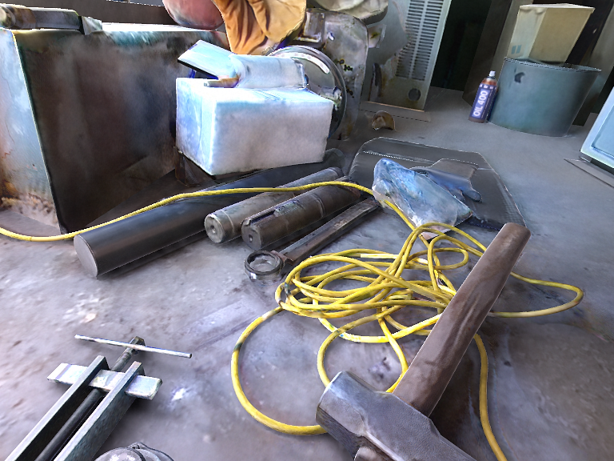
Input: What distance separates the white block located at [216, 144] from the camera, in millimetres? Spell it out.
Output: Five hundred thirty millimetres
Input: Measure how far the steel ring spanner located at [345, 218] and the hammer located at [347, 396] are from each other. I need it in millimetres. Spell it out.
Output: Three hundred thirty-eight millimetres
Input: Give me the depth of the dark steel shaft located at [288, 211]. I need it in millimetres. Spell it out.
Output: Four hundred ninety-eight millimetres
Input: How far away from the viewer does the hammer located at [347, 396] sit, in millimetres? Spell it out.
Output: Two hundred sixty millimetres
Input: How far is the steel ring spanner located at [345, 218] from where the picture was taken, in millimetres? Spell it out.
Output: Five hundred sixty-six millimetres
